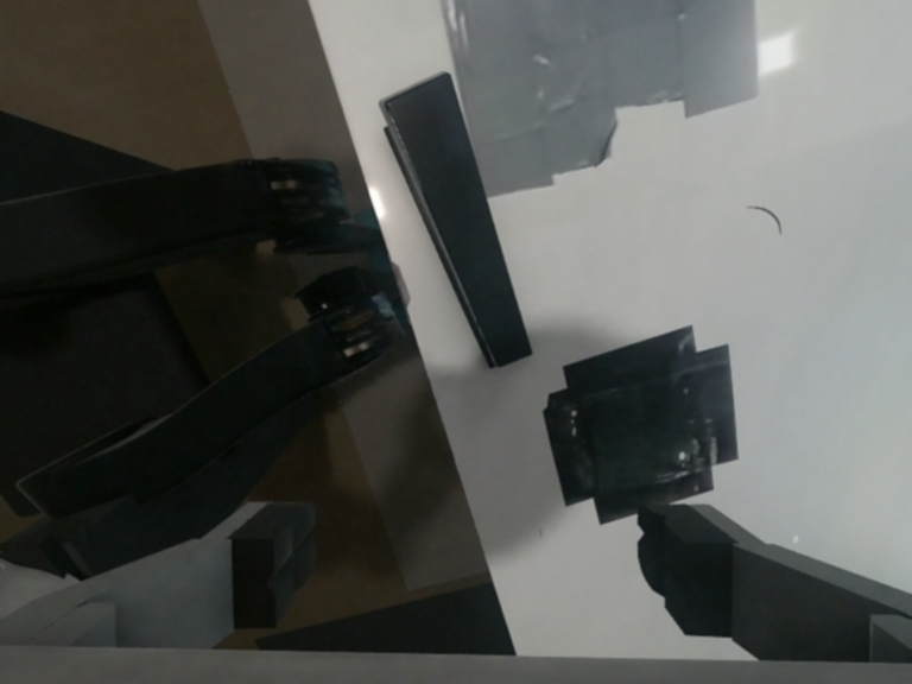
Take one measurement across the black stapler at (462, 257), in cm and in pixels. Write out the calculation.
True size ≈ 14.9 cm
Endpoints: (412, 84), (495, 366)
Size in pixels = √((495 - 412)² + (366 - 84)²) = 294 px
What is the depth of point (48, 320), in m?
0.501
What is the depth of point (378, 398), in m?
1.036
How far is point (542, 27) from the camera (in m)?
0.197
